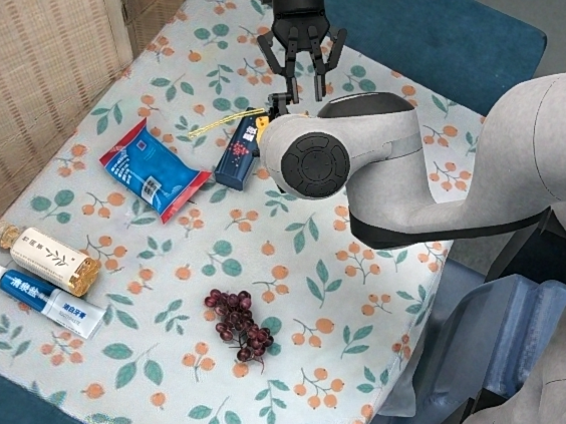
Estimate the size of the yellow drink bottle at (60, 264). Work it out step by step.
Real size ≈ 16.5 cm
Opposite edges: (4, 233), (93, 282)
Size in pixels = √((93 − 4)² + (282 − 233)²) = 102 px
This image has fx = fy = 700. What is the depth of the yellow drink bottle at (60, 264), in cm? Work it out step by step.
Distance from the camera = focal length × real size ÷ size in pixels = 700 × 16.5 ÷ 102 = 113.2 cm
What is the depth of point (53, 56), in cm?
126.8
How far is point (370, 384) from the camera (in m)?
1.144
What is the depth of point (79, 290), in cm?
114.8
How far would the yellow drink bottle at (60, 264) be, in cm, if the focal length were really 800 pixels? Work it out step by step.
Distance from the camera = focal length × real size ÷ size in pixels = 800 × 16.5 ÷ 102 = 129.4 cm
